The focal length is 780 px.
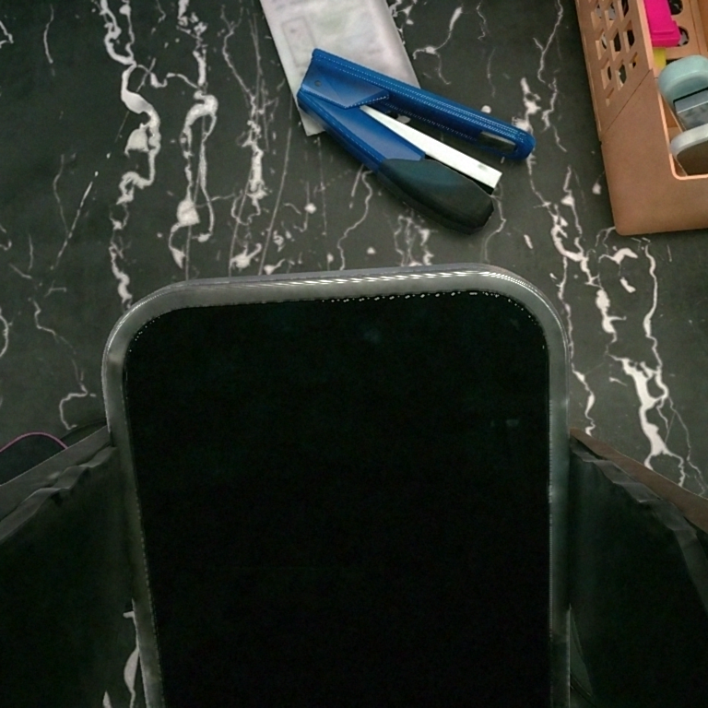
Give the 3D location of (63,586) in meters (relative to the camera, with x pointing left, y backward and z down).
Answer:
(0.040, -0.106, 0.032)

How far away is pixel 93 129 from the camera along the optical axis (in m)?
0.517

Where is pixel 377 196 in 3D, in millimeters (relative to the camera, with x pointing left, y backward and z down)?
(-15, -511, -103)

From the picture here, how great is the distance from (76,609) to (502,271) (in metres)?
0.081

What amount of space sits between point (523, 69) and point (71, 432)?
0.378 m

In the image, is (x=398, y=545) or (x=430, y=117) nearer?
(x=398, y=545)

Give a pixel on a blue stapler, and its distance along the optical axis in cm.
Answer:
[348,92], 49.1 cm

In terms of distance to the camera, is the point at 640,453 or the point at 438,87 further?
the point at 438,87

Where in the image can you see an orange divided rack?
(629,167)

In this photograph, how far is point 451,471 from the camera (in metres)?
0.130

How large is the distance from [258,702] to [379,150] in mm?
397

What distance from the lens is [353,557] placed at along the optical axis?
0.134 meters

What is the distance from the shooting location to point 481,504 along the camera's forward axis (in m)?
0.131

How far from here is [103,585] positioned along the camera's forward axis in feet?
0.403

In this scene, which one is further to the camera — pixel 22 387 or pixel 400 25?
pixel 400 25

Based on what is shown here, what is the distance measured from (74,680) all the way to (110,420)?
0.039 m

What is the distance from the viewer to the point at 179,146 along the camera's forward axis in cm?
51.6

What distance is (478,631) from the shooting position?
0.137 metres

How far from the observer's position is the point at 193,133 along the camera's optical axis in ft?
1.698
